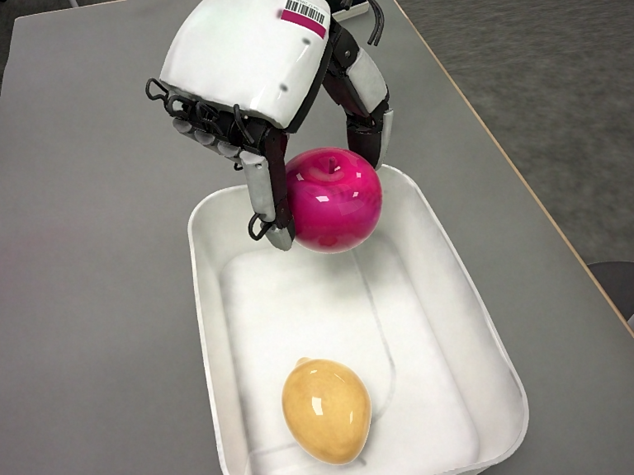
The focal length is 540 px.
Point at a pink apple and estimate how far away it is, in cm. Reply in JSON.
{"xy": [347, 208], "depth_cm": 36.0}
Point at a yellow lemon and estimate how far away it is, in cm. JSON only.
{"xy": [333, 432], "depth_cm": 38.1}
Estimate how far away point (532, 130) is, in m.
1.842
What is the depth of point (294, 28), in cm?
29.7
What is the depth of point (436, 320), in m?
0.473
